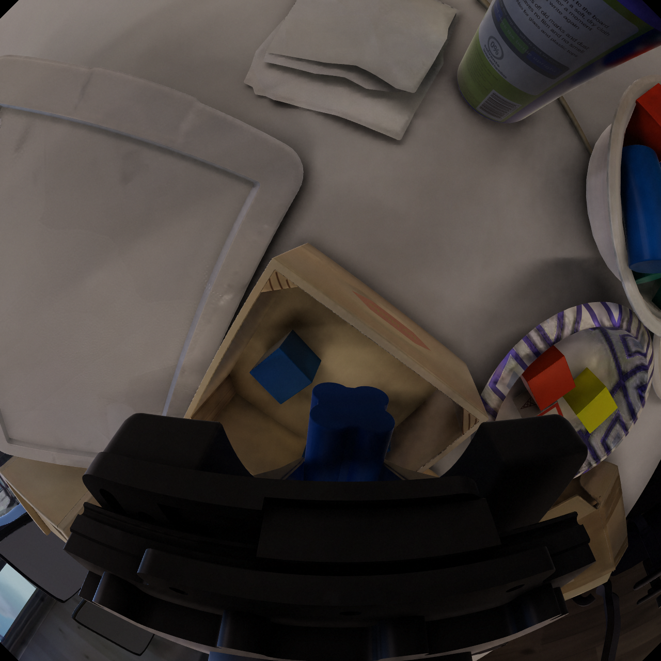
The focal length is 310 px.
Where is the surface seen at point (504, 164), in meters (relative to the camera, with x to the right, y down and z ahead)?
(0.103, -0.097, 0.147)

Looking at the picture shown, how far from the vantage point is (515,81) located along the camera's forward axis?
8.4 centimetres

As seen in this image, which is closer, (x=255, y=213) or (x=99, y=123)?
(x=99, y=123)

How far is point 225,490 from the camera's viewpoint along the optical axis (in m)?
0.04

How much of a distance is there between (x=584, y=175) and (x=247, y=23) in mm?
242

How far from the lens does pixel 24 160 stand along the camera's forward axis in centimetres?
8.6

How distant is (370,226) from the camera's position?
0.577 ft

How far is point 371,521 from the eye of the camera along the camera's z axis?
0.03 metres

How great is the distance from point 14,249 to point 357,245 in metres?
0.21

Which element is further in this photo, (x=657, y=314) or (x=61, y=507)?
(x=61, y=507)

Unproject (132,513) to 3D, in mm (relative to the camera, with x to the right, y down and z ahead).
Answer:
(-32, 29, 37)

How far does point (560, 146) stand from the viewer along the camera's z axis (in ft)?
0.44

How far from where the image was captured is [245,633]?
2.4 centimetres

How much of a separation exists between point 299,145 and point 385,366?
15.0cm

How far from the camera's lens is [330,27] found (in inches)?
4.92

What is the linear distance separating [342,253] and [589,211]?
0.519 feet

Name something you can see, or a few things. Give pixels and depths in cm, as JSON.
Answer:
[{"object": "blue cube", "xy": [287, 359], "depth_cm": 18.0}, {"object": "white napkin", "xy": [373, 88], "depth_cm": 13.8}, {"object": "yellow cube", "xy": [595, 407], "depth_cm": 15.6}, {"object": "blue clover block", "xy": [331, 446], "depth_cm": 11.9}]

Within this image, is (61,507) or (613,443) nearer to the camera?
(613,443)
